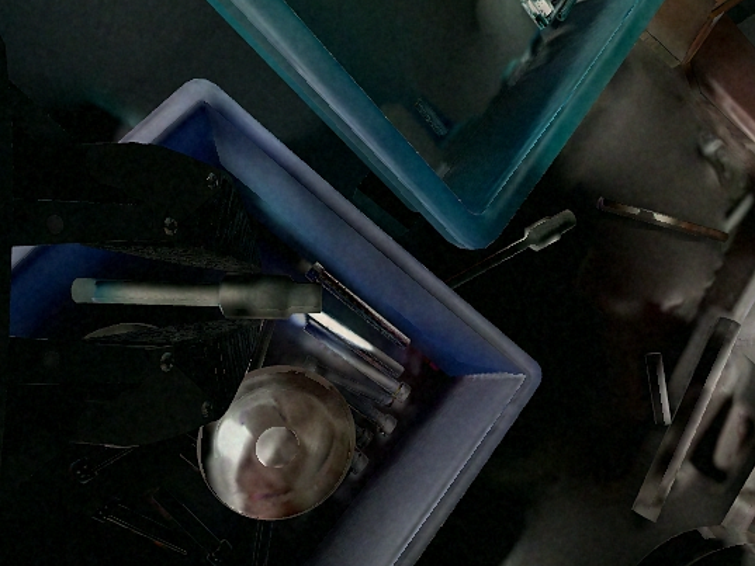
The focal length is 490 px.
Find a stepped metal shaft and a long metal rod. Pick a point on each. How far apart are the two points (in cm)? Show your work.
Stepped metal shaft: at (263, 302), depth ≈ 18.5 cm
Long metal rod: at (686, 415), depth ≈ 32.5 cm
Gap across the image ≈ 24.3 cm
Depth gap = 32.5 − 18.5 = 14.0 cm
Total distance = √(gap across the image² + depth gap²) = √(24.3² + 14.0²) = 28.0 cm
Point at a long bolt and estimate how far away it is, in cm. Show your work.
Location: (149, 525)
Opposite edges: (99, 505), (192, 545)
Size in pixels = √((192 − 99)² + (545 − 505)²) = 101 px
Physical size ≈ 4.7 cm
Distance from the camera = focal length × physical size / size in pixels = 490 × 4.7 / 101 = 22.8 cm
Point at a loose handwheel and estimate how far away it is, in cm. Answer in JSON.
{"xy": [250, 448], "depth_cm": 23.6}
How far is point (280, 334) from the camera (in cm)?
26.3
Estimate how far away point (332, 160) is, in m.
0.283
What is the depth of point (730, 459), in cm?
35.2
